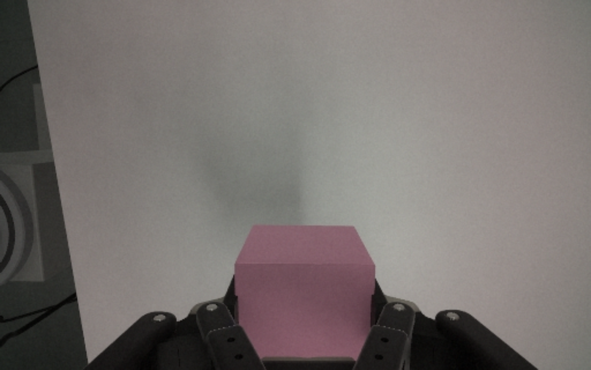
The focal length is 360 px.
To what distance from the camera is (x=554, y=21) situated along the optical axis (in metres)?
0.284

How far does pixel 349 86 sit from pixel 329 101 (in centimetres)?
2.0

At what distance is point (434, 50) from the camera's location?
0.287 m

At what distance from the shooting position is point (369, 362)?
10.0 centimetres

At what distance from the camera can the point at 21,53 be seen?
1014 mm

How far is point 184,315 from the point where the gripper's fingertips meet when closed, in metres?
0.178

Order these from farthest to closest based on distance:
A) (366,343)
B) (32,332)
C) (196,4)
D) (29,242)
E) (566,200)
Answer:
1. (32,332)
2. (29,242)
3. (566,200)
4. (196,4)
5. (366,343)

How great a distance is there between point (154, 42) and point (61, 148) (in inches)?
4.62

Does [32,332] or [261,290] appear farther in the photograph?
[32,332]

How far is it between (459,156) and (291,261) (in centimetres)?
20.9

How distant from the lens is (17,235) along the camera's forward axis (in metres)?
0.437

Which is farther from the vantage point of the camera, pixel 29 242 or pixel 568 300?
pixel 29 242

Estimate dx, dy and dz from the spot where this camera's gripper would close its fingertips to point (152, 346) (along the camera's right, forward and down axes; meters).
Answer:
(-0.052, -0.067, 0.002)

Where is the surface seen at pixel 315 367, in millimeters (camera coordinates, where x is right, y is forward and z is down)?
(6, 108, 55)

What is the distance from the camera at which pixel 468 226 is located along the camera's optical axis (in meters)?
0.308

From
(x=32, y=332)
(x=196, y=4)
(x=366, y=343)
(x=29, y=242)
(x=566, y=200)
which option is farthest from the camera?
(x=32, y=332)

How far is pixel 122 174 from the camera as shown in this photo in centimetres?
30.0

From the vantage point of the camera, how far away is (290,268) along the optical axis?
0.501 feet

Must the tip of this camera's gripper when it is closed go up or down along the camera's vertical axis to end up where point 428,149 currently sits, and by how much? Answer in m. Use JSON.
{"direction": "up", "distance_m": 0.082}

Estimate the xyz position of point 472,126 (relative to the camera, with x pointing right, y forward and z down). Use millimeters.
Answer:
(146, 296, -48)

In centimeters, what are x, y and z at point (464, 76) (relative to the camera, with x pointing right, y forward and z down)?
(13.7, 29.0, -8.7)

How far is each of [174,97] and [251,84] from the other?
0.207 ft

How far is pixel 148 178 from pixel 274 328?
19.6cm

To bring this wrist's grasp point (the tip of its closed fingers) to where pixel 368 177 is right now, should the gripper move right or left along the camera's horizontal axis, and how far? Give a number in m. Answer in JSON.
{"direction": "right", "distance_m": 0.058}

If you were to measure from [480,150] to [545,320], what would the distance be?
167mm

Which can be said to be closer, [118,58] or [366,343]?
[366,343]

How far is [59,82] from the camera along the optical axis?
29.0 centimetres
